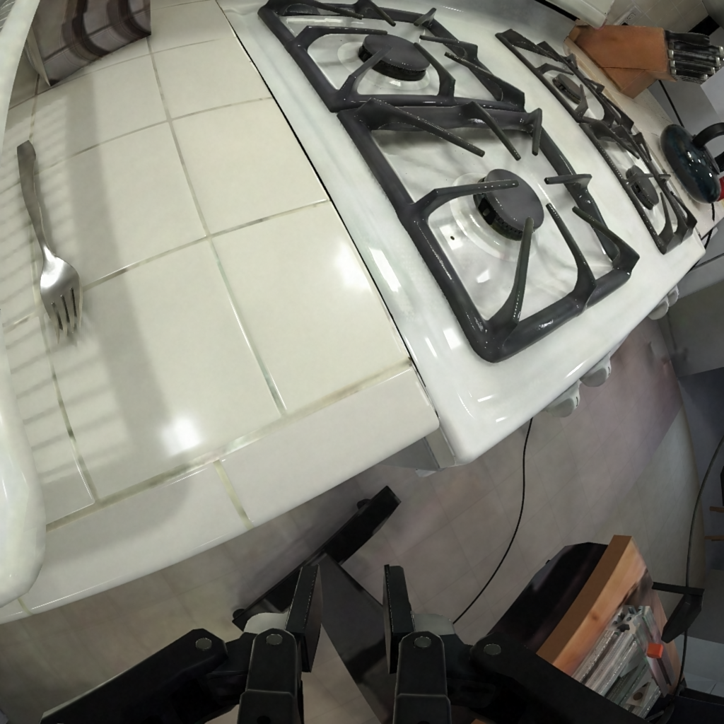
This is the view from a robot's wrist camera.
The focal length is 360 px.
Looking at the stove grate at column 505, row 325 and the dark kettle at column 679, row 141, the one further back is the dark kettle.
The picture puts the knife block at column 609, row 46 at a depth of 47.7 cm.
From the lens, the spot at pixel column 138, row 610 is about 78.6 cm away.
